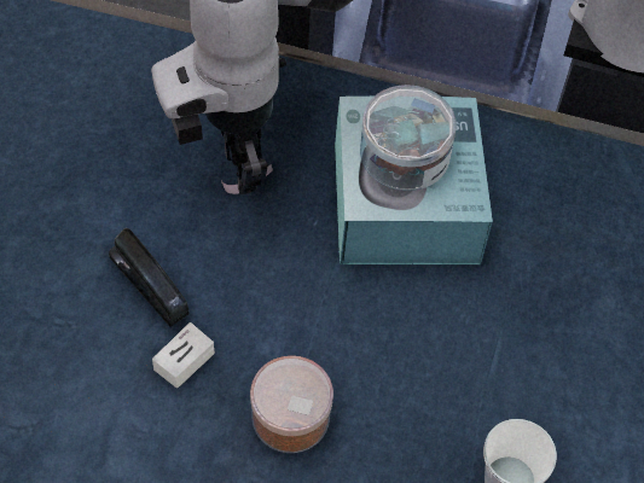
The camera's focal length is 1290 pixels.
1. How far is the point at 598,237 from where the picture was taken?
1.55 m
2. How far is the clear round jar at 393,174 from where the picture was taken?
1.43 m
3. How far is the small white box at 178,359 from where the picture was taken?
1.41 m
4. How far is the teal box at 454,213 from where the picture was taken?
1.44 m
5. How far is the white paper cup at 510,441 from where the picture was taken?
1.35 m
6. How far is the black stapler at 127,261 from where the picture was taken?
1.45 m
